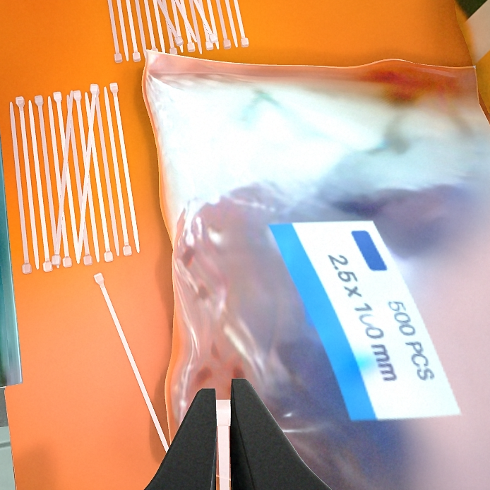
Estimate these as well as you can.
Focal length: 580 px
- How far apart are the jaw tips and the white zip tie at (18, 102)? (Unit: inches)
- 10.1in
